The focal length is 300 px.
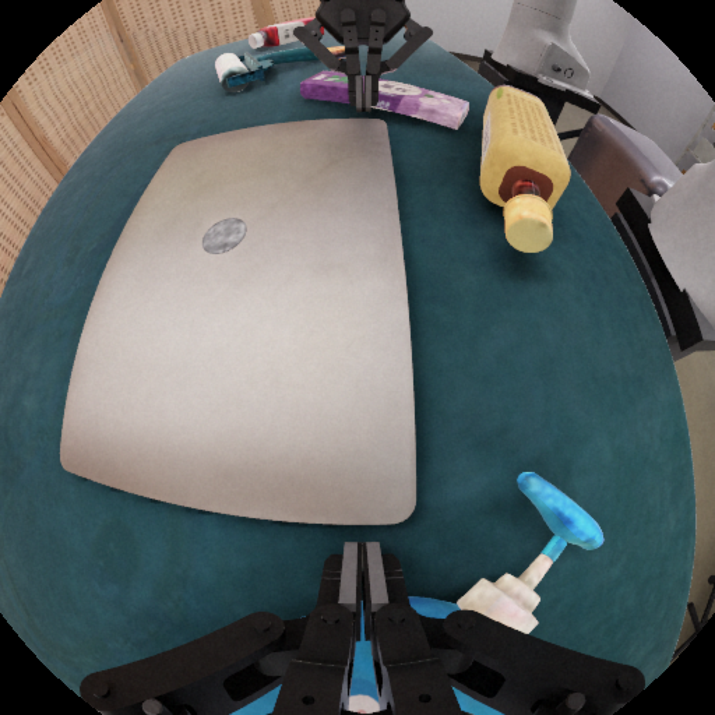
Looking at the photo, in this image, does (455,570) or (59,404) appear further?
(59,404)

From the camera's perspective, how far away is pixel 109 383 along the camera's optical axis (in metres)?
0.13

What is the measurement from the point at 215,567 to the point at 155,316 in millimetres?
139

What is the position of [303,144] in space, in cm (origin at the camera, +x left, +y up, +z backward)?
(4.2, 16.8, -19.5)

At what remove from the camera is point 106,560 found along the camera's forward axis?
4.25 inches

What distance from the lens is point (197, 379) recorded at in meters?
0.13

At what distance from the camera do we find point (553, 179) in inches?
5.56

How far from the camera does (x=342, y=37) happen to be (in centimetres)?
15.7

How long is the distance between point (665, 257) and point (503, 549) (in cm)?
27.1

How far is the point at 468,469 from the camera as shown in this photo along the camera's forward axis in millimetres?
132

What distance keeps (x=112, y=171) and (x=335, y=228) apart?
1.108 ft

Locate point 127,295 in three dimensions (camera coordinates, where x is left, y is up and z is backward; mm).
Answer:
(145, 39, -150)

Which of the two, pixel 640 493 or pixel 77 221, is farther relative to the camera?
pixel 77 221

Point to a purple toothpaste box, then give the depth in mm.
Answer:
[398,104], 225 mm

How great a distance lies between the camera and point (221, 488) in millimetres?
116

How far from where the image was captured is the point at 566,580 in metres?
0.11

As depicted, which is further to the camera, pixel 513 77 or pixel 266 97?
pixel 513 77

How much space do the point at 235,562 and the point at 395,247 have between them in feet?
0.60

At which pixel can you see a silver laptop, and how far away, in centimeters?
(293,331), 14.0 centimeters
